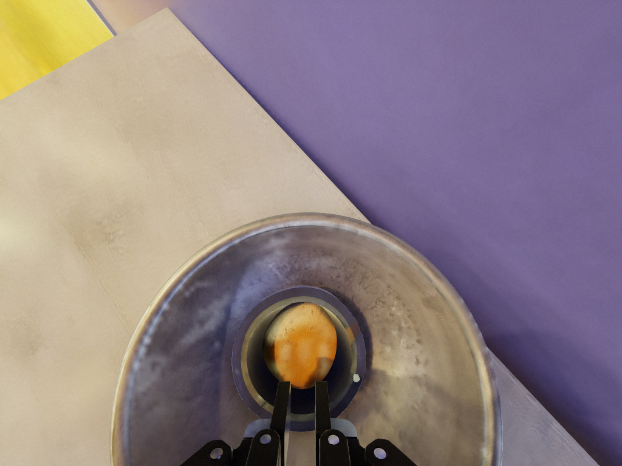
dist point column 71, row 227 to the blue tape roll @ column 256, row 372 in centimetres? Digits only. 22
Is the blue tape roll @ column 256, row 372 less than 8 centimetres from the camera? Nope
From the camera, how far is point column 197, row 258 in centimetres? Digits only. 13
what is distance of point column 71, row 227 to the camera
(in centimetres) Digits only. 22
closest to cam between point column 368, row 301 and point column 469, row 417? point column 469, row 417
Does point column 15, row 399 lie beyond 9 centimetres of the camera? Yep
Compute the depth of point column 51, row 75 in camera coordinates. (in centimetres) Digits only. 25
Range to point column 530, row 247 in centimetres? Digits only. 12
